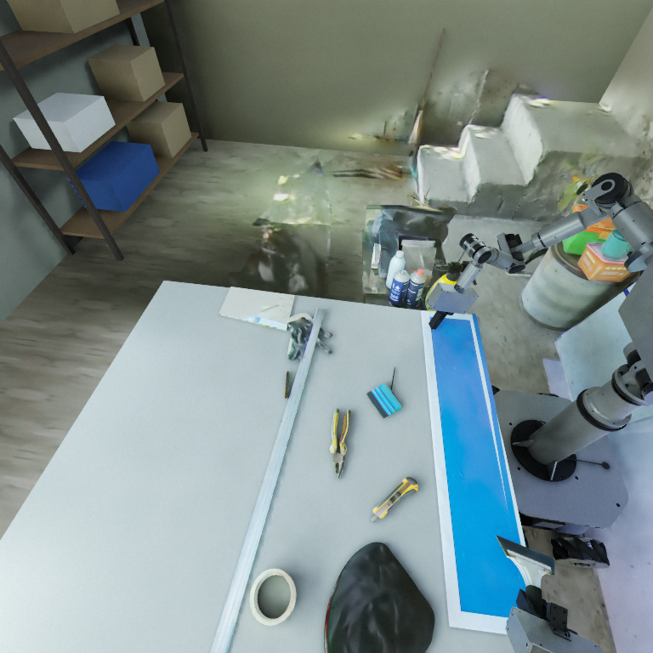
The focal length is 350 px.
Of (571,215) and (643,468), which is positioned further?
(643,468)

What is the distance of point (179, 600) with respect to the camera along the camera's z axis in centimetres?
76.5

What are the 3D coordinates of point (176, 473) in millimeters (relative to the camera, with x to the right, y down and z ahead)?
(-401, 392, 931)

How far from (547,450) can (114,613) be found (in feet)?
4.657

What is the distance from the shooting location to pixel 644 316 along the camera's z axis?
34.12 inches

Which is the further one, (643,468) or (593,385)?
(593,385)

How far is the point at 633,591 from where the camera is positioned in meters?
1.291

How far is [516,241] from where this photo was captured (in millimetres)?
1240

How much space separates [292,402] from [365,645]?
22.46 inches

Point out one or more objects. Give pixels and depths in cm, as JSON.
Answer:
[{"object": "off-white rectangular sheet", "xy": [264, 303], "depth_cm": 130.4}, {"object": "metal ruler", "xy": [249, 554], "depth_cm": 81.5}, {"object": "work glove", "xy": [302, 326], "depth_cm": 122.1}, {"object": "tape roll", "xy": [259, 581], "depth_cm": 74.9}, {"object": "utility knife", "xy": [401, 488], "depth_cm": 89.9}]

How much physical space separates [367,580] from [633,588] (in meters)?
1.244

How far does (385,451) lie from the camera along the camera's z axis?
3.196 ft

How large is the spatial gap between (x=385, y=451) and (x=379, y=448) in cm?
1.8

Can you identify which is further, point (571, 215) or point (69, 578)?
point (571, 215)

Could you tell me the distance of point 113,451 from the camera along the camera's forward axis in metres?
0.963

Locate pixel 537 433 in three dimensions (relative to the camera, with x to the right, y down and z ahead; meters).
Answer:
(0.829, 0.419, 1.365)

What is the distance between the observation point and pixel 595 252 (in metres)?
1.791

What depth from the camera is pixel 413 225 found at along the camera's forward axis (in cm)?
178.5
